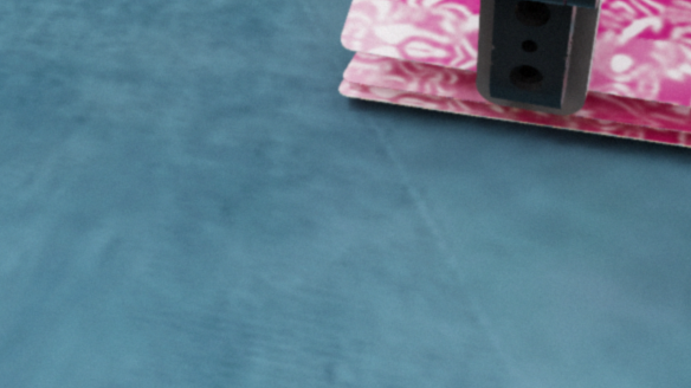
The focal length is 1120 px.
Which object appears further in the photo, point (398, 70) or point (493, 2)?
point (398, 70)

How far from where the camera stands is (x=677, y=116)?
23.8 centimetres

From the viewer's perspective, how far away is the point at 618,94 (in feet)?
0.760

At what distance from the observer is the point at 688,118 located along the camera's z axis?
0.237 m

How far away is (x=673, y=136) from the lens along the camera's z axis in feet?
0.777

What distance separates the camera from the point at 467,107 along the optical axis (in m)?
0.248

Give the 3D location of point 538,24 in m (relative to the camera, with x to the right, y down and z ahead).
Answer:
(0.035, -0.031, 0.208)

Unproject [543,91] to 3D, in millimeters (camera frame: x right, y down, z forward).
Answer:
(38, -20, 219)

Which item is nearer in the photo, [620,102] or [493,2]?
[493,2]

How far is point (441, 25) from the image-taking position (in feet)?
0.801

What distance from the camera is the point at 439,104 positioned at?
0.249 meters

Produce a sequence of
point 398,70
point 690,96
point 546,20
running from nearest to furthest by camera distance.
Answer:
point 546,20 → point 690,96 → point 398,70

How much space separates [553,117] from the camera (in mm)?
244

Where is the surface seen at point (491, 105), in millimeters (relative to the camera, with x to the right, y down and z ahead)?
(32, -19, 248)

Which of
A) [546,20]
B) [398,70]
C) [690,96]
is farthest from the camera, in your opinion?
[398,70]

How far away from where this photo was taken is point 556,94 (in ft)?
0.716

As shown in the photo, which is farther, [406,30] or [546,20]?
[406,30]

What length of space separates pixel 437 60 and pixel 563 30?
1.55 inches

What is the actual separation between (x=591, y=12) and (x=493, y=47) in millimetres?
19

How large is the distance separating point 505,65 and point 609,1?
0.136 ft
